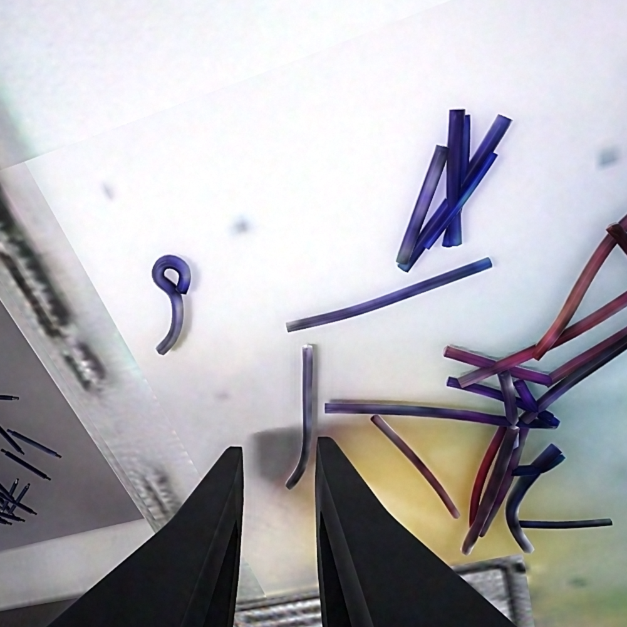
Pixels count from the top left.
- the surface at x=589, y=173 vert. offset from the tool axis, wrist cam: up by 61 millimetres
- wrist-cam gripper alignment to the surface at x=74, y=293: left by 41 millimetres, then up by 38 millimetres
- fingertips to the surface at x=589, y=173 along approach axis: 5 millimetres
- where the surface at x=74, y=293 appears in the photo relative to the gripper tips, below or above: above
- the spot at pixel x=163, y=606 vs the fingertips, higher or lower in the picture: lower
